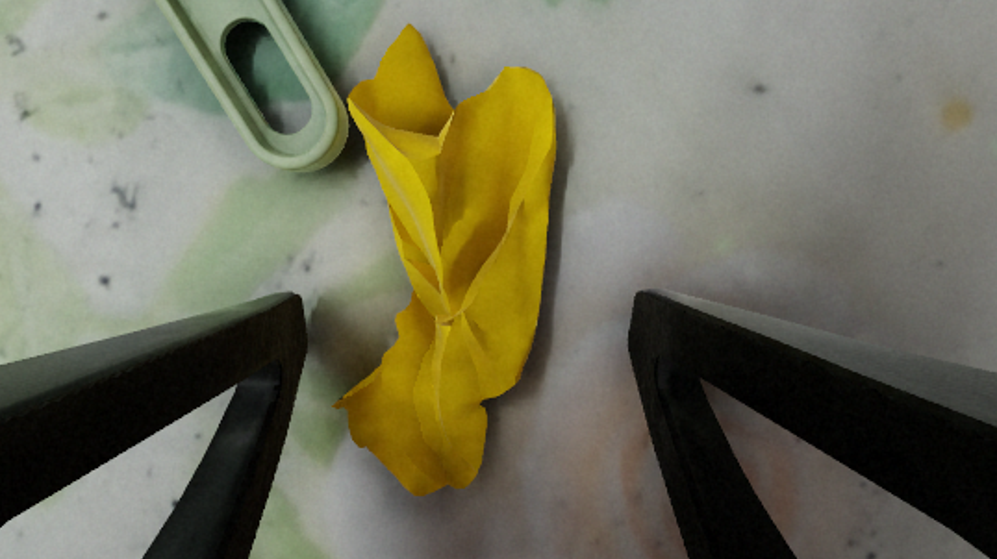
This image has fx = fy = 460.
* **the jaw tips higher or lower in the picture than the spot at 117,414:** Higher
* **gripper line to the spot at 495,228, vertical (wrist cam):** Up 16 mm
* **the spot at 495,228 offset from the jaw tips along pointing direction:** 6 mm
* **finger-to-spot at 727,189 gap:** 57 mm
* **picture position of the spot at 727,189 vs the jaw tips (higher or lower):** Higher
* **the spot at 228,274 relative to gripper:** Left 47 mm / up 5 mm / forward 9 mm
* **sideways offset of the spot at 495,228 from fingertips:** Right 5 mm
